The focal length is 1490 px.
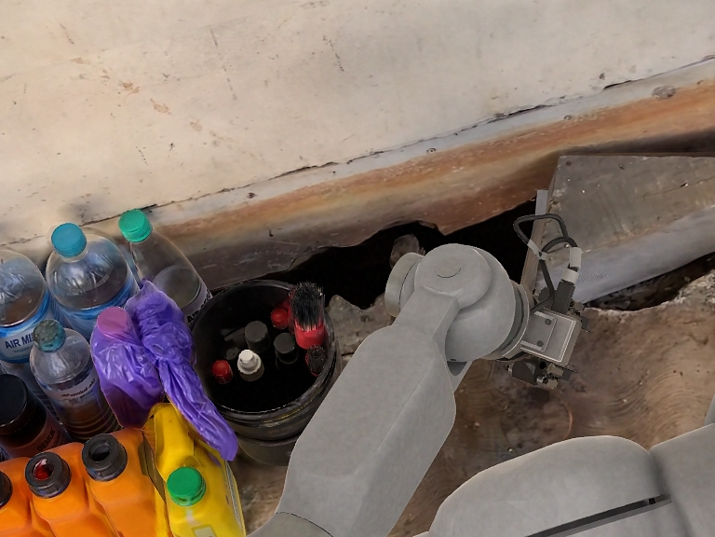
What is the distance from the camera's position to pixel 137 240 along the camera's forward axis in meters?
1.599

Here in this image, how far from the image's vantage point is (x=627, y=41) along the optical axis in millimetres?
1547

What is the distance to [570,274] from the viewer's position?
1289 millimetres

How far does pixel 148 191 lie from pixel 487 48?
0.387 metres

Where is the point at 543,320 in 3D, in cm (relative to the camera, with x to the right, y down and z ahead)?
(16.0, 4.4, 128.5)

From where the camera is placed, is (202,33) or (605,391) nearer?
(202,33)

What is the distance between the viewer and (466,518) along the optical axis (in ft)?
2.757

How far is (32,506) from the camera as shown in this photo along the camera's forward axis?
154.9cm

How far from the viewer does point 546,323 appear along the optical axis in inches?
50.42

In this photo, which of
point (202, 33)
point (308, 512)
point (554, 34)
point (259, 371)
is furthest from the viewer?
point (259, 371)

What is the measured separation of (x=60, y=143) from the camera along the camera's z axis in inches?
58.60

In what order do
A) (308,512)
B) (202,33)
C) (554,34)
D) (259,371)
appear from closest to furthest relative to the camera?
(308,512)
(202,33)
(554,34)
(259,371)

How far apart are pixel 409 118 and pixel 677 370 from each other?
1.468ft

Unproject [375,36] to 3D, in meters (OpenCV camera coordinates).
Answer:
(0.018, -0.226, 1.460)

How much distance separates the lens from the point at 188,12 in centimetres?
137.5

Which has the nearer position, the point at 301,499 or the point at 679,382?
the point at 301,499

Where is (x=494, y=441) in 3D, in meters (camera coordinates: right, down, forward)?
(0.157, 0.198, 1.709)

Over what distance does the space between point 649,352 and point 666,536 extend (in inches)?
37.68

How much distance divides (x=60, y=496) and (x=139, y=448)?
96 millimetres

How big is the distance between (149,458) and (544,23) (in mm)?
620

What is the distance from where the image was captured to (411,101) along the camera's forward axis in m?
1.552

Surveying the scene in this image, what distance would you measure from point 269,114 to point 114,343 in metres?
0.284

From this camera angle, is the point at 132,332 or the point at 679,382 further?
the point at 679,382
